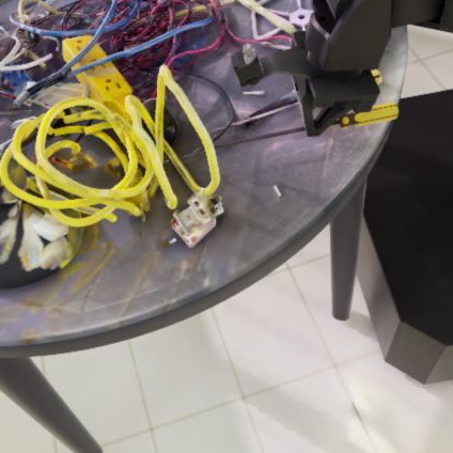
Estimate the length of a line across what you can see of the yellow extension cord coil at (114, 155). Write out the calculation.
Real span ≈ 20.0 cm
Edges: (16, 195), (201, 121)
Span in pixels = √((201 − 16)² + (195 − 121)²) = 199 px
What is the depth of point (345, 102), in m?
0.584
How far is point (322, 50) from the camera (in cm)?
52.7
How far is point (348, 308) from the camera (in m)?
1.244
